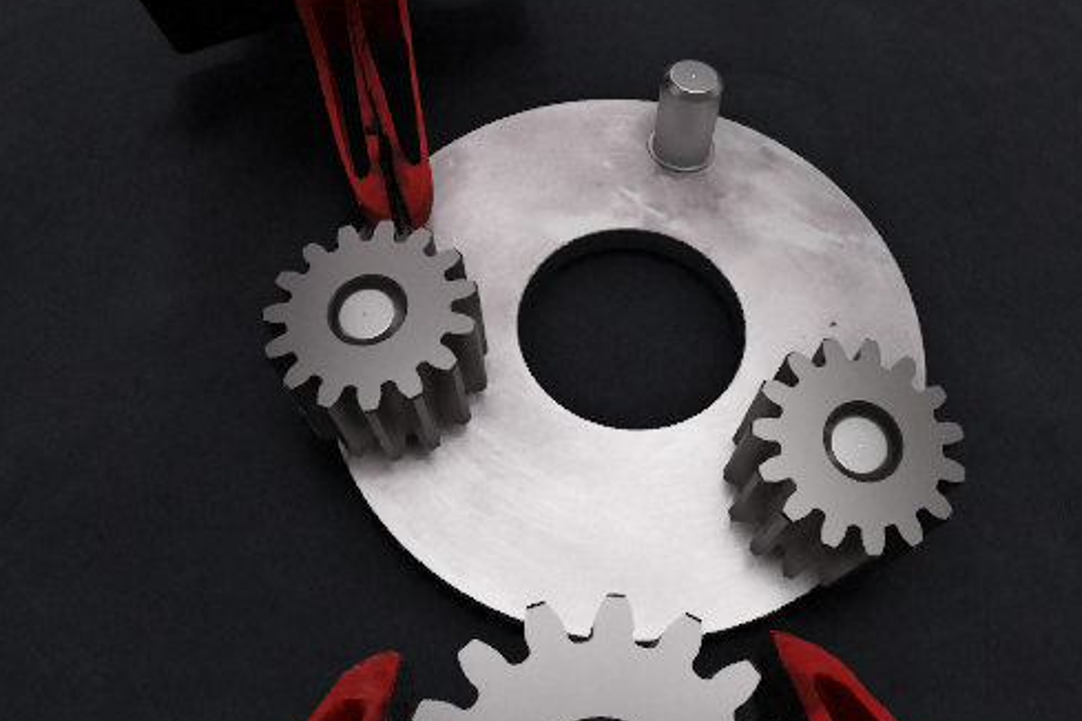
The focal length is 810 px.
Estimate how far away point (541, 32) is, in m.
0.229
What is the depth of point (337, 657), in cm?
15.7
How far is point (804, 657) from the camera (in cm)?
8.8
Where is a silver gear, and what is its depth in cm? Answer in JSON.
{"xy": [779, 485], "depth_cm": 13.6}
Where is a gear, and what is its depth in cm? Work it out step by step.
Position in the image: (310, 363)
Edge pixels: (292, 397), (474, 281)
Size in pixels = sqrt((474 - 292)**2 + (397 - 281)**2) = 216 px
Physical size ~ 4.0 cm
Depth = focal length * physical size / size in pixels = 810 * 4.0 / 216 = 15.0 cm
